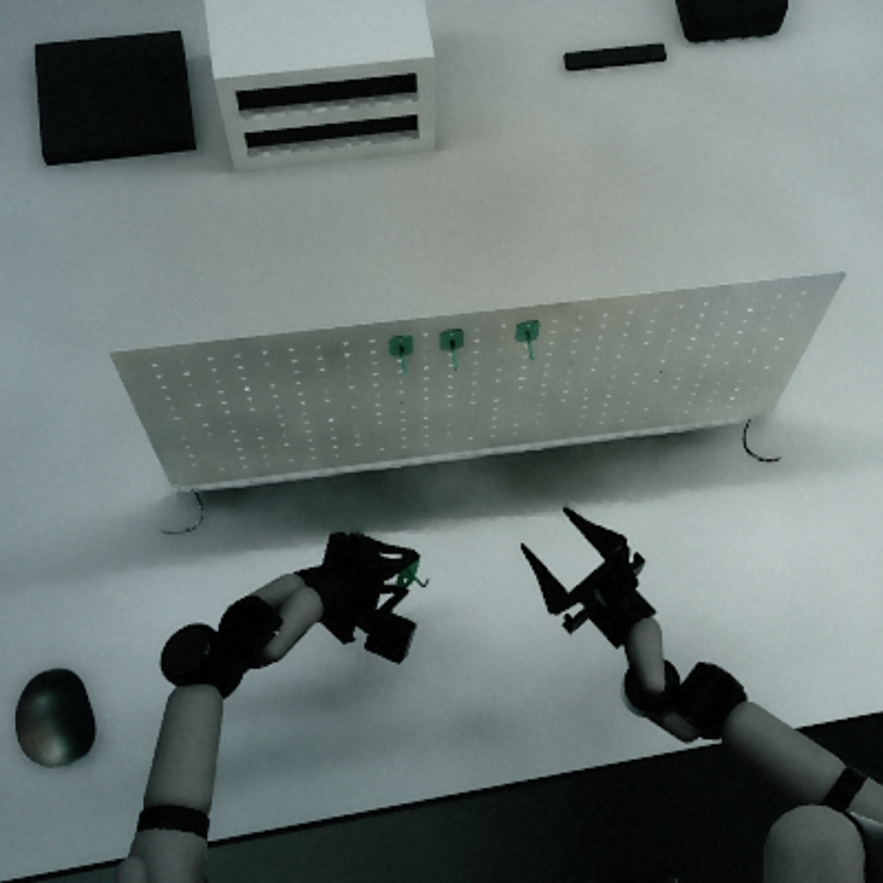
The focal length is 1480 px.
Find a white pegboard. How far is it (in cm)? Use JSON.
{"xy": [175, 360], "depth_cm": 141.2}
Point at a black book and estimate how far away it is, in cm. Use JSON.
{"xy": [151, 78], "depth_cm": 189.5}
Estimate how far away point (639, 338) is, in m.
1.55
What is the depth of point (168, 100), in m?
1.89
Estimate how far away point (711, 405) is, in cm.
175.8
